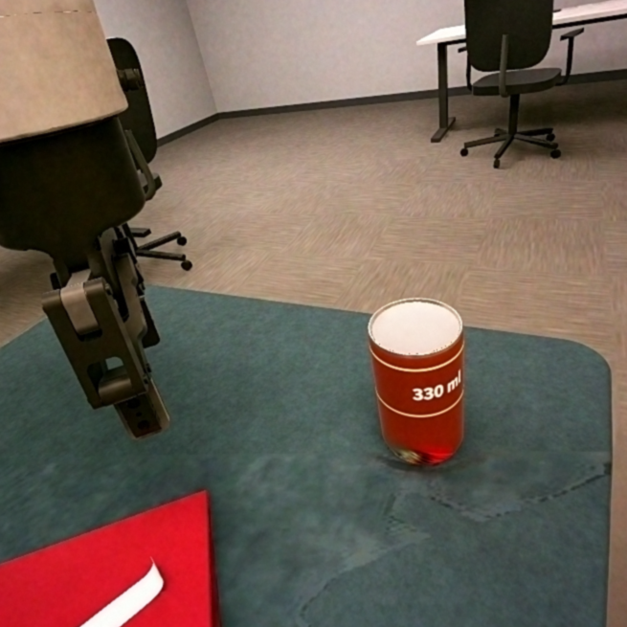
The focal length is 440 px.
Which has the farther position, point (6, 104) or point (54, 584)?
point (54, 584)

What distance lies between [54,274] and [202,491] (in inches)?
8.38

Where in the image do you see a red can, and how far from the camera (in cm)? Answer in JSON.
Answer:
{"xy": [434, 404], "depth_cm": 30.8}

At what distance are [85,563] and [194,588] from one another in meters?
0.094

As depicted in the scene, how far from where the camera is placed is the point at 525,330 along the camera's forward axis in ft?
5.028

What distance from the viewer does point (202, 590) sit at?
28.5 cm

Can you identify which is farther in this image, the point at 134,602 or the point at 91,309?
the point at 134,602

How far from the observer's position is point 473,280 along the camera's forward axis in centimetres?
183.0

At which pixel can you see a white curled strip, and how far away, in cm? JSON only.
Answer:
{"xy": [142, 592], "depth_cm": 29.2}

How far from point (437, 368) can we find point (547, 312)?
150.7cm

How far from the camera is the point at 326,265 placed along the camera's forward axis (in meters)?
2.160

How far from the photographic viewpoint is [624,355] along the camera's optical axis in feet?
4.472

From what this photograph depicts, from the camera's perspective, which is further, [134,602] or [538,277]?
[538,277]

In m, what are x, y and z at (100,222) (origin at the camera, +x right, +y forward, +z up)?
(-0.099, 0.203, 0.043)

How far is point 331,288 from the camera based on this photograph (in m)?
1.981

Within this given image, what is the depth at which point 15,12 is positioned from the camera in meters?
0.153

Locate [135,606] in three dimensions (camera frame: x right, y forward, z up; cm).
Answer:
(-11.2, 28.5, -18.3)

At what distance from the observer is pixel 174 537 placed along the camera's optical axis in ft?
1.064

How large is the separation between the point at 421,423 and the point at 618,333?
1.453 metres
